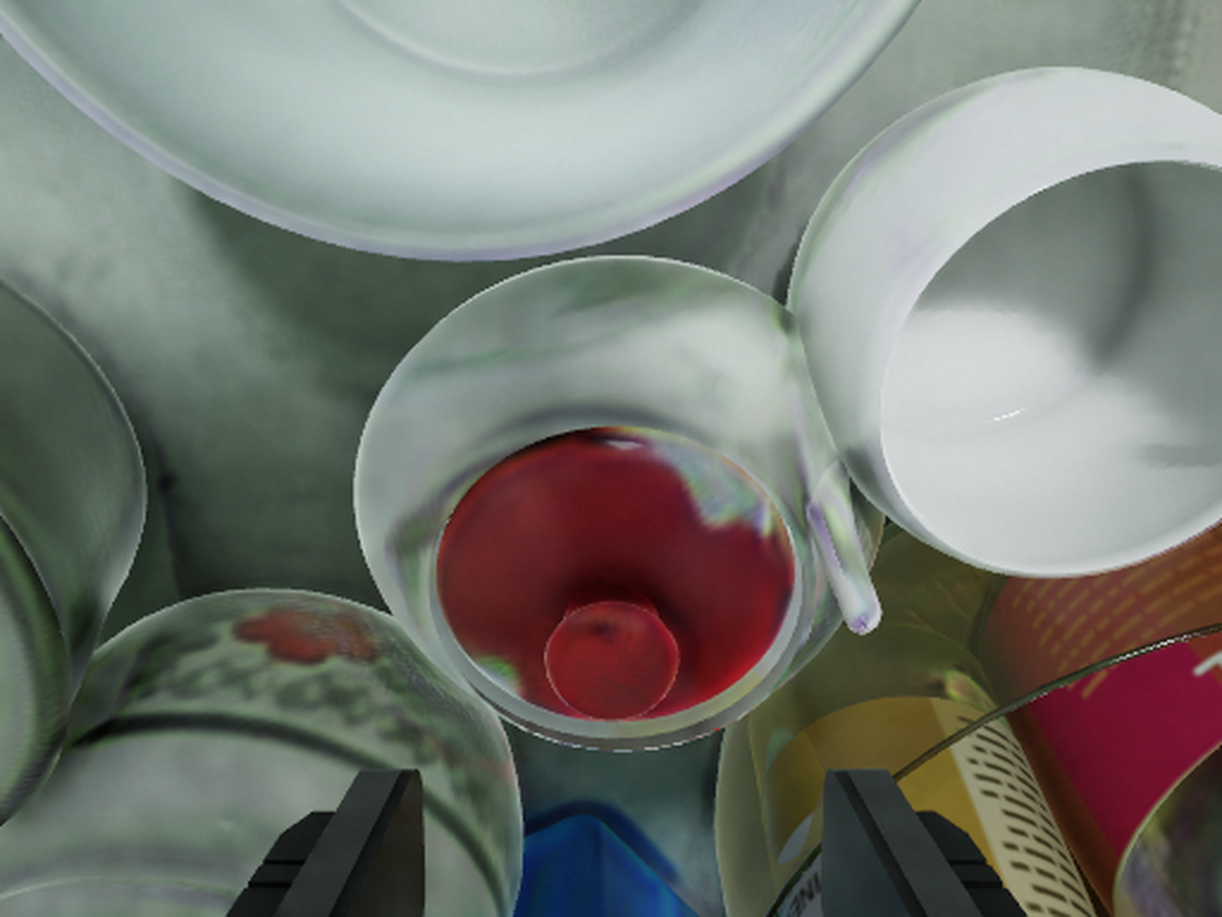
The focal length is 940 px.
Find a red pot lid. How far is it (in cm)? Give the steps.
Pixel: (693, 559)
Edge pixels: (429, 582), (801, 582)
Size in pixels = 801 − 429 = 372 px
True size ≈ 7.9 cm
Distance = focal length × true size ÷ size in pixels = 940 × 7.9 ÷ 372 = 20.0 cm
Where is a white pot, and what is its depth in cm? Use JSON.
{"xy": [509, 378], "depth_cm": 19.9}
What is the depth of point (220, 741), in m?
0.229
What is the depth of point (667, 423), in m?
0.191
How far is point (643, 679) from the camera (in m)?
0.179
